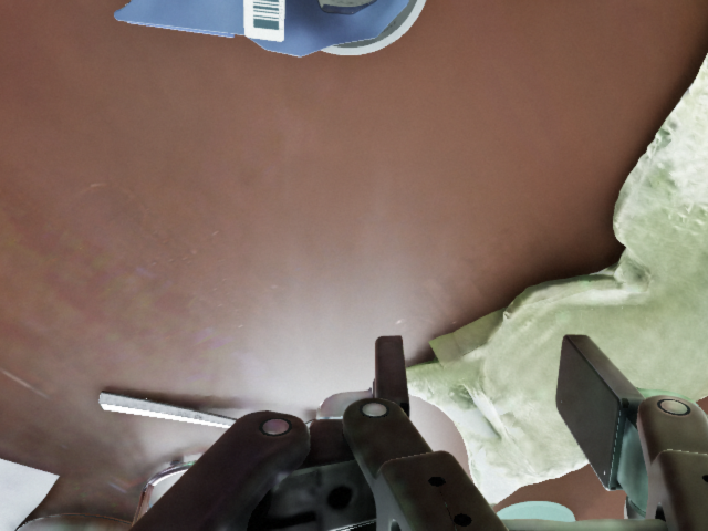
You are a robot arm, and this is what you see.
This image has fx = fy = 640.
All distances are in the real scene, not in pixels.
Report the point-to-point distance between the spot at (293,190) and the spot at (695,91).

17.2 centimeters.

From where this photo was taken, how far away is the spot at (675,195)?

27.2 centimeters.

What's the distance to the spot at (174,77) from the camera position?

26.4 centimeters.

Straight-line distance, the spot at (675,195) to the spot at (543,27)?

9.4 centimeters.

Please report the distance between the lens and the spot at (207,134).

28.1 centimeters.

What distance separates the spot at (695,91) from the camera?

23.9 centimeters.

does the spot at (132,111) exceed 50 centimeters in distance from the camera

No.

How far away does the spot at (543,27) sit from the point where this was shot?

24.4 centimeters.

